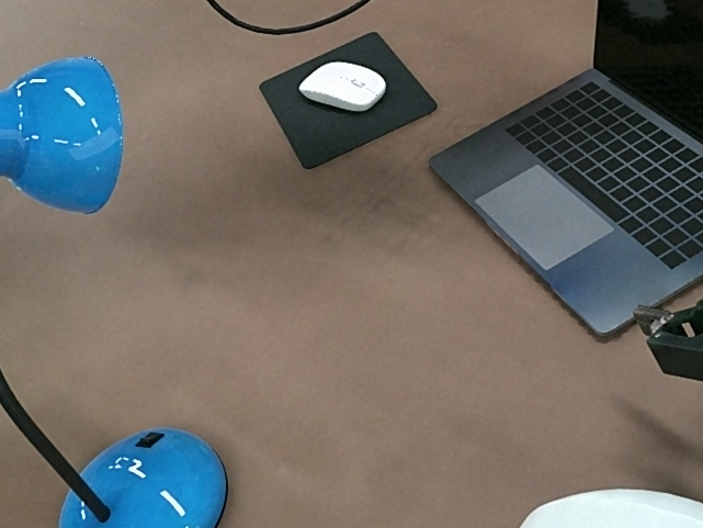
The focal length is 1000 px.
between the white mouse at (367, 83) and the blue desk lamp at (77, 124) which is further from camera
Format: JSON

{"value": "white mouse"}

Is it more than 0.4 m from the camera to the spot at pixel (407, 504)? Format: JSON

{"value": true}

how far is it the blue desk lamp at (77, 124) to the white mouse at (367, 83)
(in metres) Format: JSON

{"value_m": 0.534}

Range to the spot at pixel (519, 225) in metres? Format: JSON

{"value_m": 0.921}

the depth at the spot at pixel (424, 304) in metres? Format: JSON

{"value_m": 0.903}

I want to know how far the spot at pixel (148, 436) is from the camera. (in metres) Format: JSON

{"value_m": 0.843}

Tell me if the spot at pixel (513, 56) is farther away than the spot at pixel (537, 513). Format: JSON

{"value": true}

